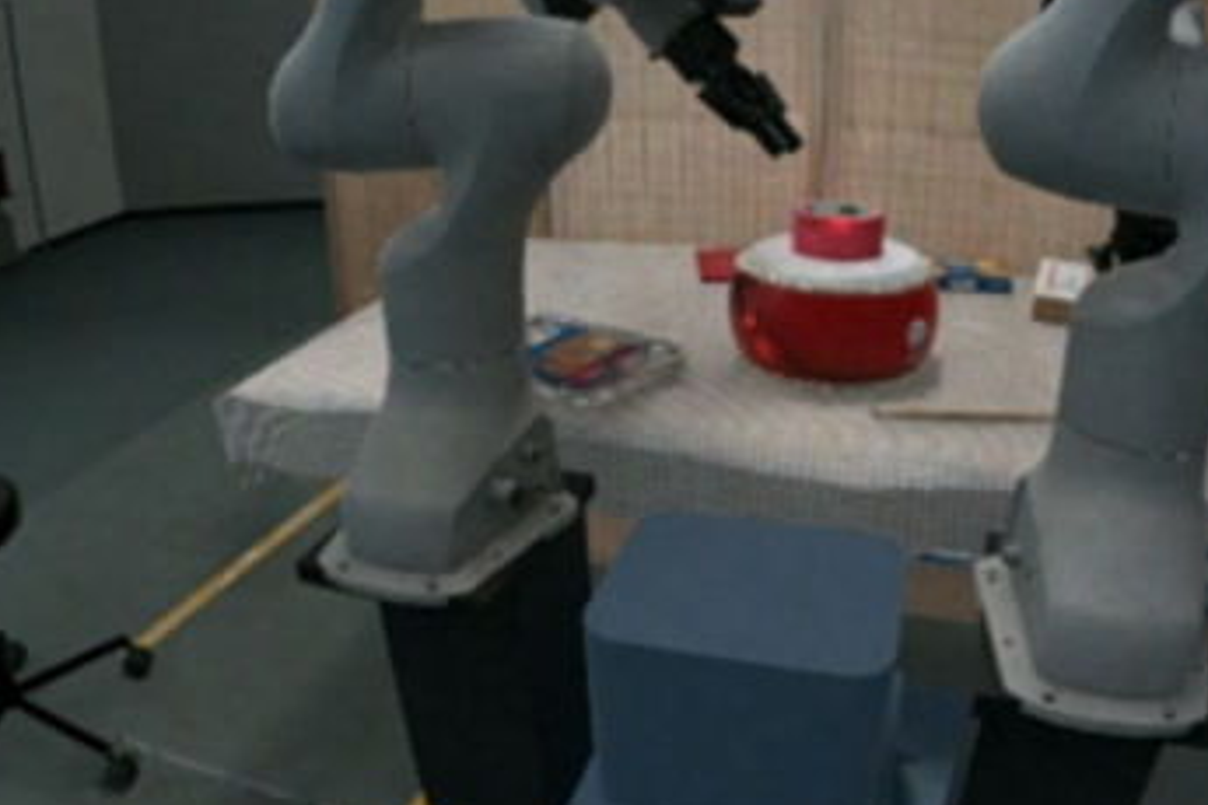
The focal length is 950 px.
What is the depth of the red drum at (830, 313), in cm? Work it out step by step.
Actual size: about 22.9 cm
Edges: (728, 313), (937, 313)
Apparent size = 937 - 728 = 209 px
Depth = focal length * actual size / apparent size = 950 * 22.9 / 209 = 104.1 cm
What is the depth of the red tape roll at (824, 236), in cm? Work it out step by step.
Actual size: about 10.3 cm
Edges: (791, 231), (885, 231)
Apparent size = 885 - 791 = 94 px
Depth = focal length * actual size / apparent size = 950 * 10.3 / 94 = 104.1 cm
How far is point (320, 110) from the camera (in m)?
0.594
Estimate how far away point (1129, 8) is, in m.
0.417
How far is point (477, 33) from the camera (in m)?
0.578
